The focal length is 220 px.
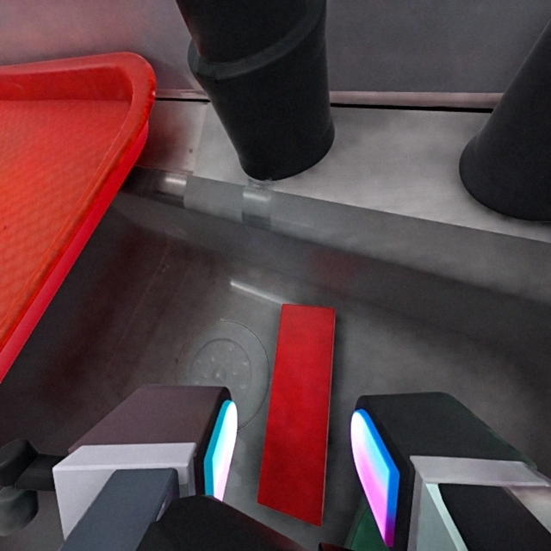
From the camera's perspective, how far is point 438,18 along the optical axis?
0.071 m

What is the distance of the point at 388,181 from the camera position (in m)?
0.081

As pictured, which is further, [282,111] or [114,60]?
[114,60]

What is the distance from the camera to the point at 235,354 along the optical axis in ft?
0.454

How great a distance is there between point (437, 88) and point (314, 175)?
0.058 meters

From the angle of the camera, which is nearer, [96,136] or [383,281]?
[383,281]

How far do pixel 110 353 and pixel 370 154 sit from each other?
20.5cm

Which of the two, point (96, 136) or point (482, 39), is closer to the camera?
point (482, 39)

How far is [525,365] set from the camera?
0.282 ft

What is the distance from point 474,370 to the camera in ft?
0.336

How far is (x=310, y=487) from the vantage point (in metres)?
0.096

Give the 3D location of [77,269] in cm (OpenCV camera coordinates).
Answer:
(-15.1, -0.5, 17.1)

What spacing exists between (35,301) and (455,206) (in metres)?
0.163

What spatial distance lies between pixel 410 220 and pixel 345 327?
0.236ft

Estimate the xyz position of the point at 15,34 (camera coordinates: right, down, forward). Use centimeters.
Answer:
(-17.1, -15.9, 14.8)

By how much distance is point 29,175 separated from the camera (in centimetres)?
14.3

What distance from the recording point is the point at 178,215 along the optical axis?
4.63 inches

